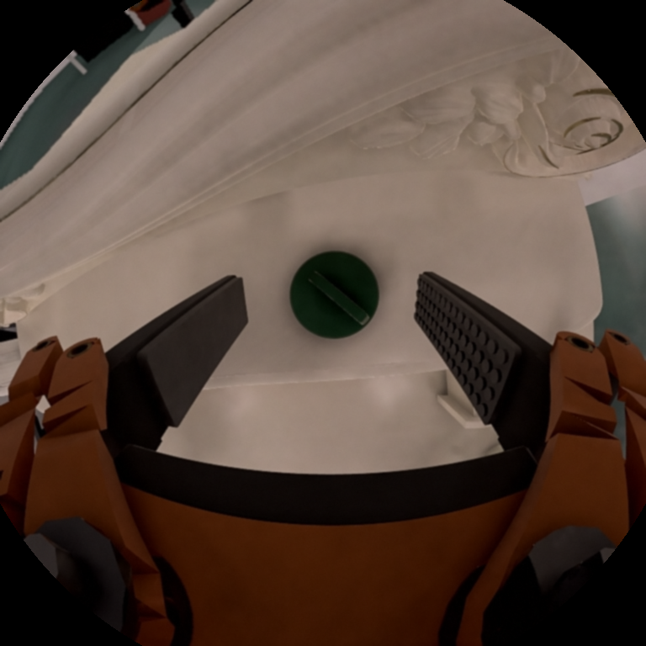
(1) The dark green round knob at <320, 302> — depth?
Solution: The image puts the dark green round knob at <320, 302> at a depth of 5.8 in.
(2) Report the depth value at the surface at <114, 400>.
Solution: The surface at <114, 400> is at a depth of 1.3 in.
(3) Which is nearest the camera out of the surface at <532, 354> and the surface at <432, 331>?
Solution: Of the surface at <532, 354> and the surface at <432, 331>, nearest the camera position is the surface at <532, 354>.
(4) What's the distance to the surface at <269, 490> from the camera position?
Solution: The range from the camera to the surface at <269, 490> is 0.7 in.
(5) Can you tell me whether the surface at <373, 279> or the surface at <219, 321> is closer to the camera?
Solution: Comparing the surface at <373, 279> with the surface at <219, 321>, the nearer to the camera is the surface at <219, 321>.
